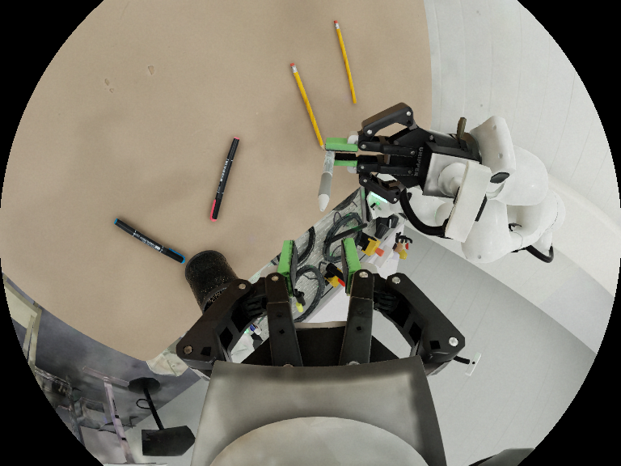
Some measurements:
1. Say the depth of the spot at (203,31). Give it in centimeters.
16.2 cm from the camera.
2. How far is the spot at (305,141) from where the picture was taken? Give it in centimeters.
It's about 36.8 cm away.
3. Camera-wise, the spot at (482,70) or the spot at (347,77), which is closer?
The spot at (347,77) is closer.
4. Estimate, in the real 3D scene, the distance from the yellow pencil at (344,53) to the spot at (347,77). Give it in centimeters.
~5.2 cm
